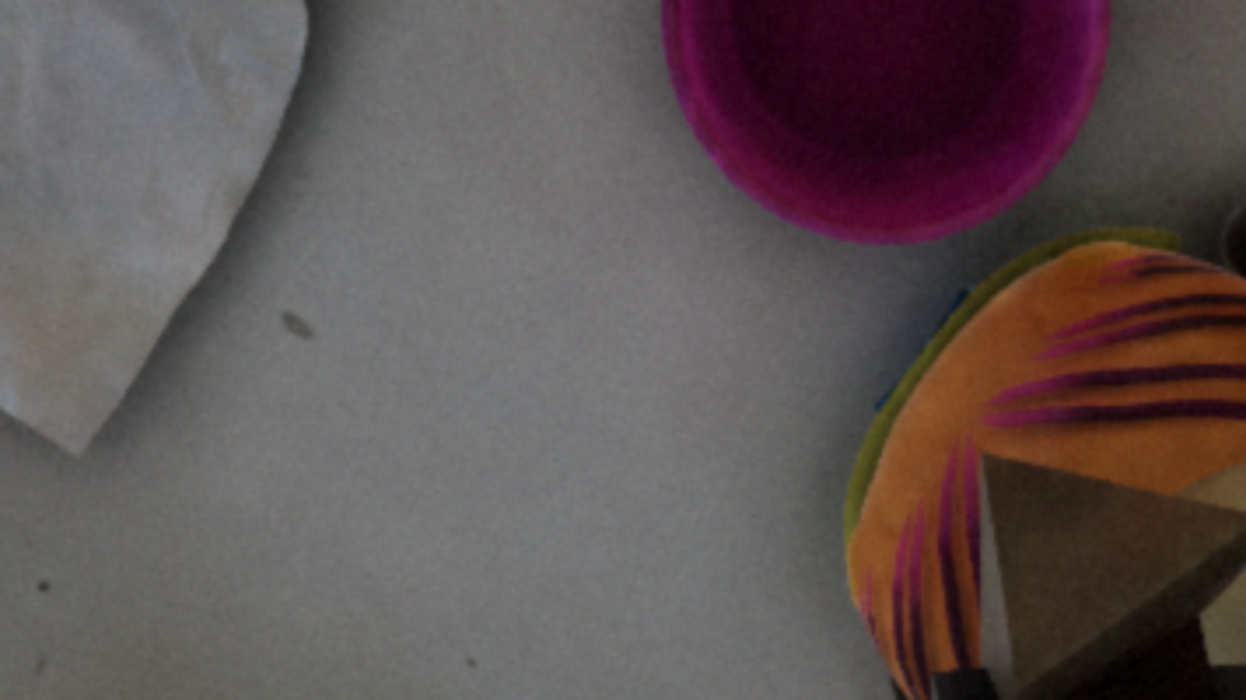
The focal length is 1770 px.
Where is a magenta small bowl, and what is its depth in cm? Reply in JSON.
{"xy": [806, 40], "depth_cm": 26.9}
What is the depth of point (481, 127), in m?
0.275
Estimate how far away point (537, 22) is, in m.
0.271
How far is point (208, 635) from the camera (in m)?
0.295
